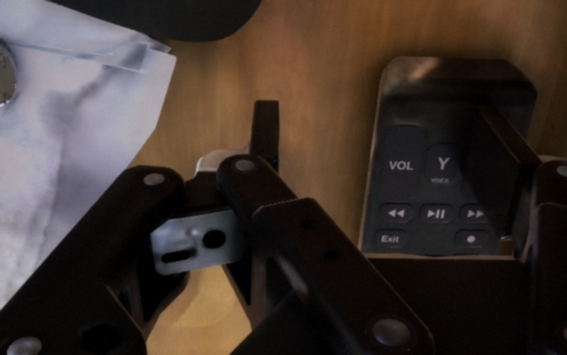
The point at (511, 3): nearer than 0.1 m to the end effector's fingertips? Yes or no? Yes.
The point at (26, 20): nearer than 0.05 m to the end effector's fingertips? Yes or no? No.
The point at (359, 59): nearer than 0.046 m to the end effector's fingertips? Yes or no? Yes.
